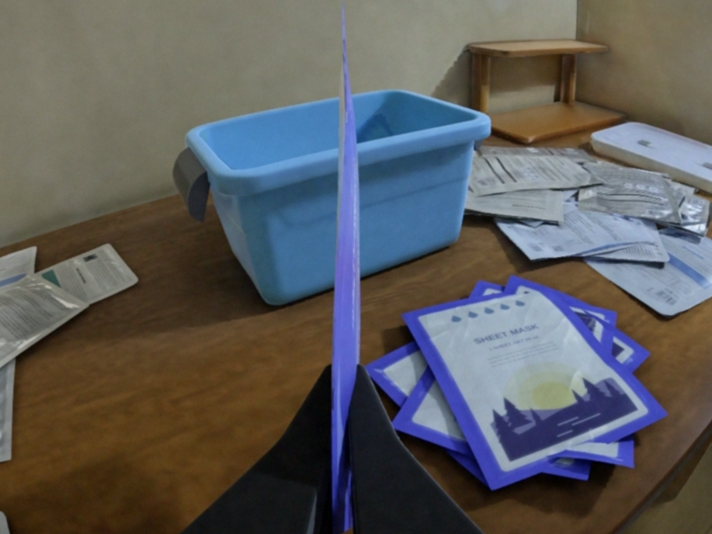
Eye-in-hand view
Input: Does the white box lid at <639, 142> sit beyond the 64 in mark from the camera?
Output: no
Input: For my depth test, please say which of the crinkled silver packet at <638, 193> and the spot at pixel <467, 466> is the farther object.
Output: The crinkled silver packet at <638, 193>, I'd say.
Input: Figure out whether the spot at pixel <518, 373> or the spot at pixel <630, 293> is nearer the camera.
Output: Looks like the spot at pixel <518, 373>.
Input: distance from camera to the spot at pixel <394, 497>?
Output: Roughly 2.3 in from the viewpoint.
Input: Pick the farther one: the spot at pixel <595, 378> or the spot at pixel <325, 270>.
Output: My answer is the spot at pixel <325, 270>.
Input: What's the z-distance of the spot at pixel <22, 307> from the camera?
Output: About 15.2 in from the camera.
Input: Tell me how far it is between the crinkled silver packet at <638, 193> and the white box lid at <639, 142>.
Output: It's about 8.8 in.
